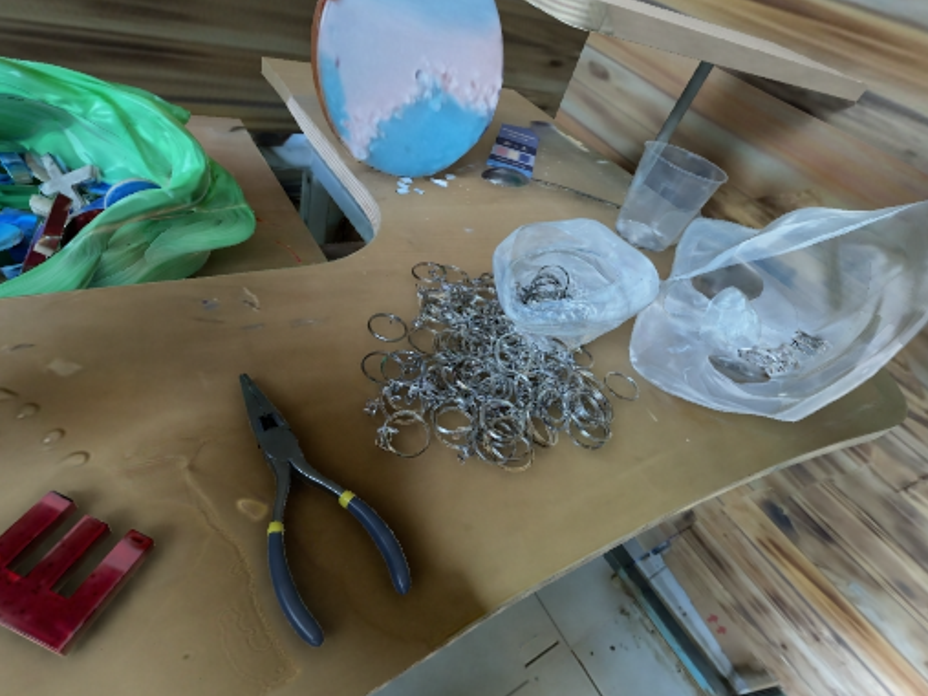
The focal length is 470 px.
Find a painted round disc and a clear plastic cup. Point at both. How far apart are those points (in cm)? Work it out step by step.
Painted round disc: pixel (414, 28), depth ≈ 37.4 cm
Clear plastic cup: pixel (659, 206), depth ≈ 43.9 cm
Offset across the image ≈ 25.5 cm
Depth offset = 43.9 − 37.4 = 6.5 cm
Straight-line distance = √(offset across the image² + depth offset²) = √(25.5² + 6.5²) = 26.3 cm
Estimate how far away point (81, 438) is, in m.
0.19
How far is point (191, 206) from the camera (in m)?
0.33
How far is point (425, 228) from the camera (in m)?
0.38
